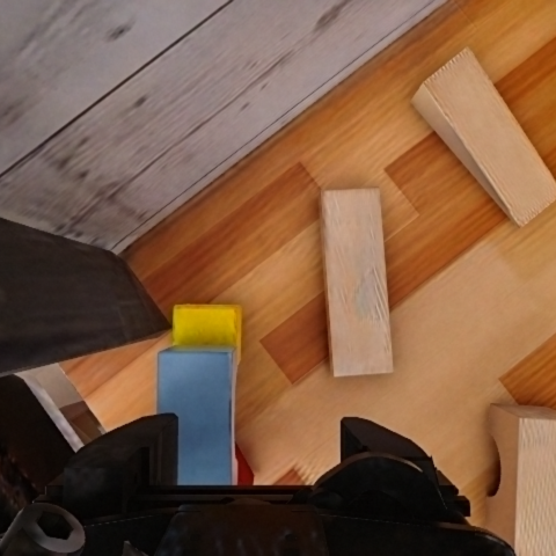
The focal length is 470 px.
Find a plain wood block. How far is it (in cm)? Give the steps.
Pixel: (345, 243)
Endpoints: (348, 189), (362, 375)
Apparent size = √((362 − 348)² + (375 − 189)²) = 187 px
Real size ≈ 9.0 cm
Depth = focal length × real size ÷ apparent size = 470 × 9.0 ÷ 187 = 22.6 cm
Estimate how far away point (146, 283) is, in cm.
24.1
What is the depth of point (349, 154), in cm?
24.4
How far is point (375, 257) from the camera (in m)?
0.226
